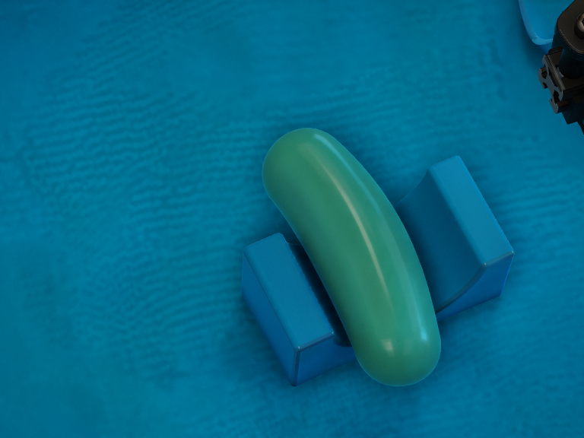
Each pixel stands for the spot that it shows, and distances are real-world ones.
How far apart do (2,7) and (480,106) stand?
13.1 cm

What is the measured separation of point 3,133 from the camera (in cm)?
57.3

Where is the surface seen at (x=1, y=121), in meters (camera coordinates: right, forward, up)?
(-0.076, 0.574, 0.026)

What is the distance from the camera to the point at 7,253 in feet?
1.839

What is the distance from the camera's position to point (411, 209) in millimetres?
552

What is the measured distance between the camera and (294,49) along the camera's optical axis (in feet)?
1.925

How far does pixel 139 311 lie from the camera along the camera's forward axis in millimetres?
556

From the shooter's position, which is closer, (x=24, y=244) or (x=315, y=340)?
(x=315, y=340)

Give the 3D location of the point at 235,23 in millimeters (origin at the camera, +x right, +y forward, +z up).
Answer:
(-15, 591, 53)

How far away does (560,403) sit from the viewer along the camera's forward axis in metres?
0.550

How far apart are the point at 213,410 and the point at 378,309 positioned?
0.052 metres

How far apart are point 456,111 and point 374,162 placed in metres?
0.027

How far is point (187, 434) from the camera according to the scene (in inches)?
21.21

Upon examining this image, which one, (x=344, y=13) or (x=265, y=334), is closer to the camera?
(x=265, y=334)

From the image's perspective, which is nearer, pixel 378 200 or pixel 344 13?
pixel 378 200

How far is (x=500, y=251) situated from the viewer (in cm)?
53.5

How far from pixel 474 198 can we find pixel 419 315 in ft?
0.116
